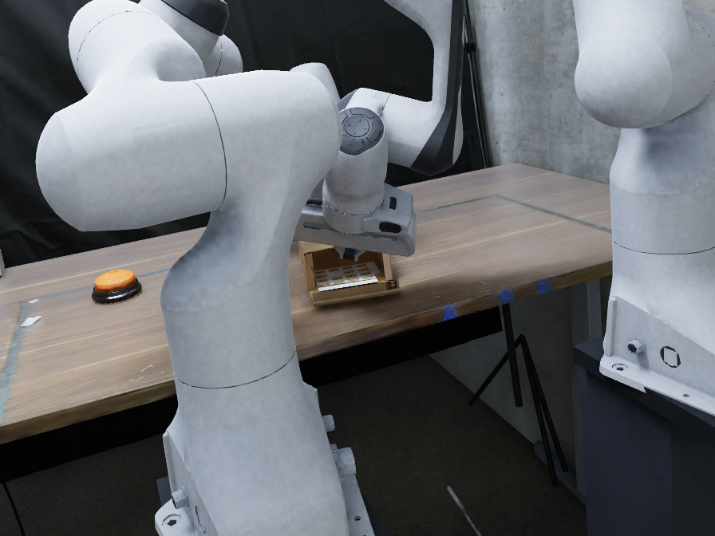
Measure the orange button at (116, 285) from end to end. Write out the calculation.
Actual size ~ 7.9 cm
Opposite edges: (93, 291), (137, 280)
Apparent size = sqrt((137 - 93)**2 + (291 - 280)**2) = 45 px
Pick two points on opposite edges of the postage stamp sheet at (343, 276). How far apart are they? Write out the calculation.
Actual size ~ 11.2 cm
Opposite edges: (316, 281), (379, 270)
Apparent size = sqrt((379 - 316)**2 + (281 - 270)**2) = 64 px
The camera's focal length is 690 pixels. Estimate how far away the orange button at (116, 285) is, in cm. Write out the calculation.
Depth = focal length * actual size / apparent size = 690 * 7.9 / 45 = 121.1 cm
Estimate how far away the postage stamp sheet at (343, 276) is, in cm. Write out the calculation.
Depth = focal length * actual size / apparent size = 690 * 11.2 / 64 = 120.7 cm
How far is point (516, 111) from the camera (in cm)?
186.7
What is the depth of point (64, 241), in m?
1.58
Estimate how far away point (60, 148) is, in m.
0.49
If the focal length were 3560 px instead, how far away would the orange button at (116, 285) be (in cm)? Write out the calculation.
Depth = focal length * actual size / apparent size = 3560 * 7.9 / 45 = 625.0 cm
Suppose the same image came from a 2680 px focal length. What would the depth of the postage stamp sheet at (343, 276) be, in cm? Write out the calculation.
Depth = focal length * actual size / apparent size = 2680 * 11.2 / 64 = 469.0 cm
